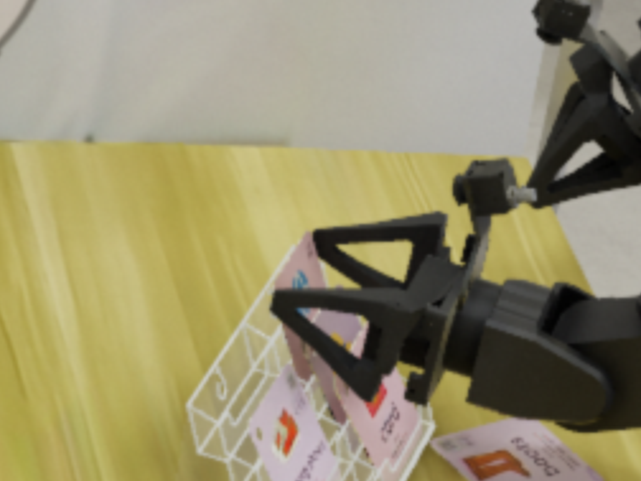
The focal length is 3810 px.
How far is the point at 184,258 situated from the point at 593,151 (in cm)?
180.3

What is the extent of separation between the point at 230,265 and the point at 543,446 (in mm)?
253

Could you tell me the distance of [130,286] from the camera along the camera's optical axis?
237.8cm

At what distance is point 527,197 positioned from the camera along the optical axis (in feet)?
7.023

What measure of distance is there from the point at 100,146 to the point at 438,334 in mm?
448

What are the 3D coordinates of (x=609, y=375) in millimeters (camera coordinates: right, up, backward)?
(163, -76, -2150)

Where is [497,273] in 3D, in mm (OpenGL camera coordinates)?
(114, -21, -2461)

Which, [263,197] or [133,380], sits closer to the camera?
[133,380]

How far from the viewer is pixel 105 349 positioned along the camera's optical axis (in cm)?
231.1

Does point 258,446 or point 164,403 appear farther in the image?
point 164,403

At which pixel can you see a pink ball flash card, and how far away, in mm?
(309, 276), 2232 mm

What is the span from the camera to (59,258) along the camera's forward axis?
2393mm

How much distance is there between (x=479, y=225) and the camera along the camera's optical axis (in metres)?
2.154

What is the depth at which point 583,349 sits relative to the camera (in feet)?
7.046

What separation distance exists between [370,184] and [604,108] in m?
0.270

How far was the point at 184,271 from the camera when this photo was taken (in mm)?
2403

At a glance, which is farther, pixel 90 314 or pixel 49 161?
pixel 49 161

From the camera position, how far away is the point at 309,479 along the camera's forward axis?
85.01 inches
